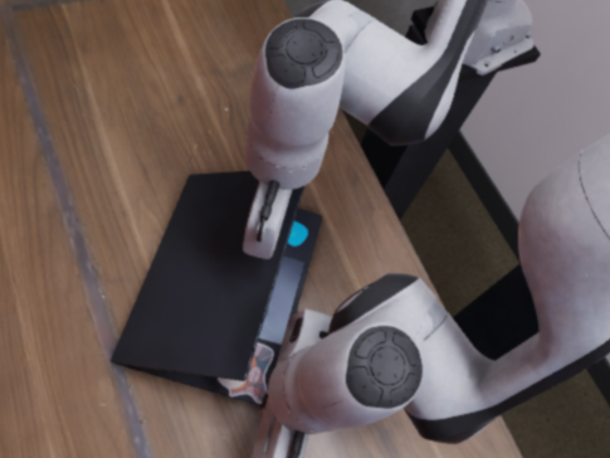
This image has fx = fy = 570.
Estimate depth: the surface at 125,242.
Answer: Roughly 83.3 centimeters
Estimate depth: the surface at 488,293.
Answer: Roughly 115.4 centimeters
Estimate depth: the surface at 600,429.
Answer: Roughly 171.9 centimeters
Estimate depth: the surface at 457,178.
Answer: Roughly 205.3 centimeters
Estimate depth: the surface at 267,237.
Answer: Roughly 63.2 centimeters
Estimate depth: the surface at 393,232.
Answer: Roughly 90.8 centimeters
